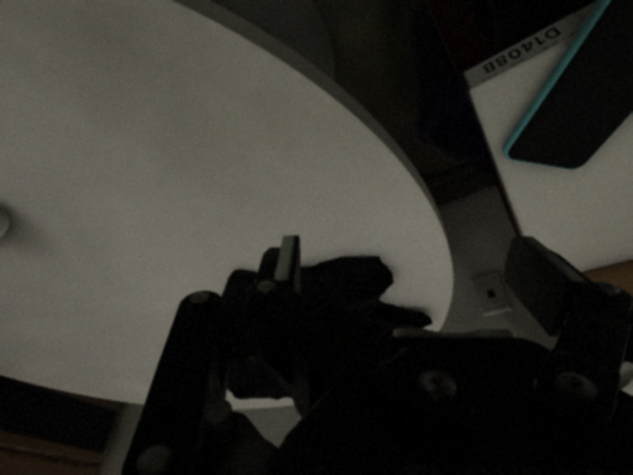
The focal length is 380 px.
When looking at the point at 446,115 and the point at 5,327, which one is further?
the point at 446,115

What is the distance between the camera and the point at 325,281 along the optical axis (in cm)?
42.8

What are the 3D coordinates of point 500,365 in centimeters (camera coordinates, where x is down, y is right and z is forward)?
(3.0, 4.2, 8.7)

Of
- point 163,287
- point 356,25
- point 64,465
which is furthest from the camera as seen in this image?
point 64,465

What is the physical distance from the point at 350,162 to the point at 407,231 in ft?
0.356

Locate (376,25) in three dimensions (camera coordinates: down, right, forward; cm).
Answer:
(-52.0, 14.7, 92.7)

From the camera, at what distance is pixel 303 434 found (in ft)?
0.232

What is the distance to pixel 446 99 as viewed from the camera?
2.866 ft

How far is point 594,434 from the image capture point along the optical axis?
0.066 metres

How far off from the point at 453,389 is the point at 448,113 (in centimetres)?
87.4

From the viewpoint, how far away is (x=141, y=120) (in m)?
0.297

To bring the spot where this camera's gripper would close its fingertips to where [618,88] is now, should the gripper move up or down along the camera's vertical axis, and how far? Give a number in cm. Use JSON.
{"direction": "up", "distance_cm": 10.4}

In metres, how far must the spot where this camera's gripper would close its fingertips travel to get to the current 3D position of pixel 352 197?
0.187

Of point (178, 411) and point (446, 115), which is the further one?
point (446, 115)

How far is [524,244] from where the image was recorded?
143mm

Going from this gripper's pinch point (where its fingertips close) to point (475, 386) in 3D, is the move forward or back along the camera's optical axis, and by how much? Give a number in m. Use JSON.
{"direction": "back", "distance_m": 0.089}

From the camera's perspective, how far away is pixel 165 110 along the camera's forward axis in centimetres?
29.0

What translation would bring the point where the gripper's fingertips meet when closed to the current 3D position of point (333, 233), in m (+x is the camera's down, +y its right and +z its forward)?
(-0.007, -0.019, 0.223)

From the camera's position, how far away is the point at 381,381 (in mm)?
73

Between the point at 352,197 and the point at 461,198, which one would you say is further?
the point at 461,198

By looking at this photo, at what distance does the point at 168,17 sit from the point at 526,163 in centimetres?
29.3

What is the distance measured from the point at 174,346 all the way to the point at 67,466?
174.5 cm

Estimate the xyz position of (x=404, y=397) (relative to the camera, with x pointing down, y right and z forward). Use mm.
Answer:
(29, 16, 69)

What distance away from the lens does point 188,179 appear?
0.344 meters

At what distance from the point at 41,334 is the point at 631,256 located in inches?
32.38

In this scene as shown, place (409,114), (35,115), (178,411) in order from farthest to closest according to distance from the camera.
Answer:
(409,114), (35,115), (178,411)

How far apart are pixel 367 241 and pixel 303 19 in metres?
0.738
